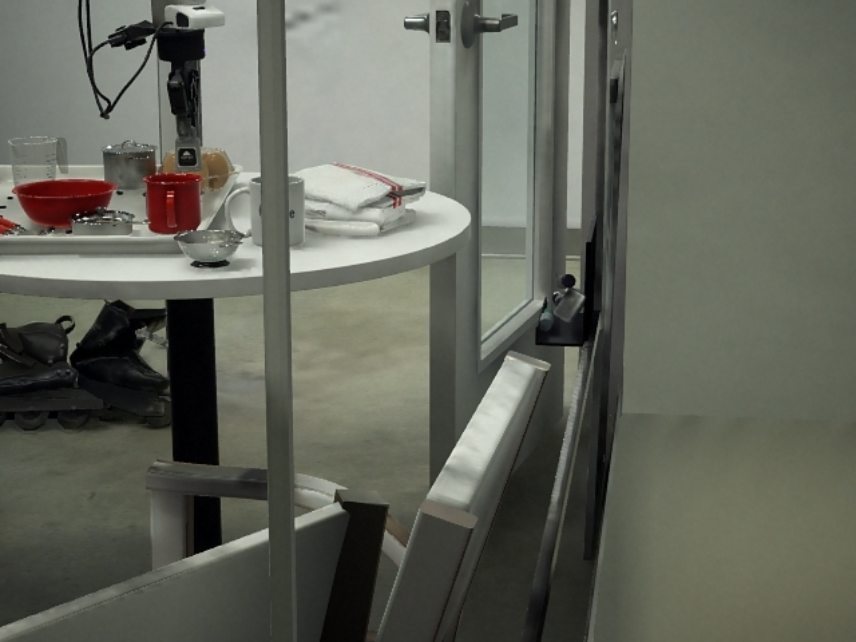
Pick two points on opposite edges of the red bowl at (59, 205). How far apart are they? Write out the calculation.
True size ≈ 13.6 cm
Edges: (20, 203), (109, 203)
Size in pixels = 109 − 20 = 89 px
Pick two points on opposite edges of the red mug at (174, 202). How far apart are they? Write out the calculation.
True size ≈ 8.1 cm
Edges: (147, 205), (200, 201)
Size in pixels = √((200 − 147)² + (205 − 201)²) = 53 px
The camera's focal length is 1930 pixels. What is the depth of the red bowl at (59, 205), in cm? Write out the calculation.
Depth = focal length × true size ÷ size in pixels = 1930 × 13.6 ÷ 89 = 294.9 cm
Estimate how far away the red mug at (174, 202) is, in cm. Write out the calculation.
Depth = focal length × true size ÷ size in pixels = 1930 × 8.1 ÷ 53 = 295.0 cm
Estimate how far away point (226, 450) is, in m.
4.277
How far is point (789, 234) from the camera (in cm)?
440.5
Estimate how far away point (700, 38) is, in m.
4.326
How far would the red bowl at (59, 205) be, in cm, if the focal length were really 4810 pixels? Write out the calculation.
Depth = focal length × true size ÷ size in pixels = 4810 × 13.6 ÷ 89 = 735.0 cm
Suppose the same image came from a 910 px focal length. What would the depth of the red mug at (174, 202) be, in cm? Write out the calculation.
Depth = focal length × true size ÷ size in pixels = 910 × 8.1 ÷ 53 = 139.1 cm
